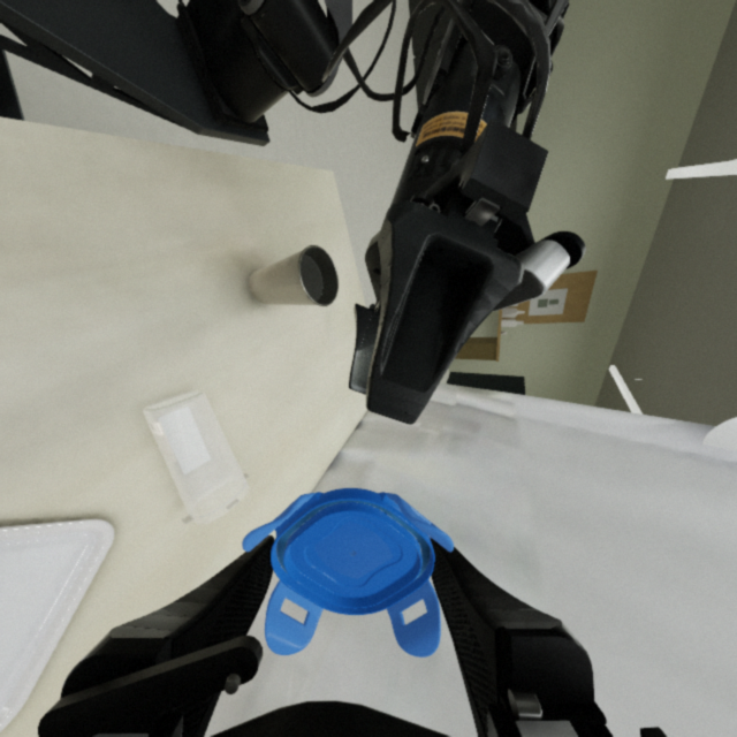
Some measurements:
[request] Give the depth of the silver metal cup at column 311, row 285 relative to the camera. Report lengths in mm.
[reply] 379 mm.
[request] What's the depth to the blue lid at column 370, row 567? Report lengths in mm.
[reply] 127 mm.
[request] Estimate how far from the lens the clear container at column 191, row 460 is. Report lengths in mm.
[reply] 284 mm.
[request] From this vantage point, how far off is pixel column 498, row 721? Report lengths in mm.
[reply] 57 mm.
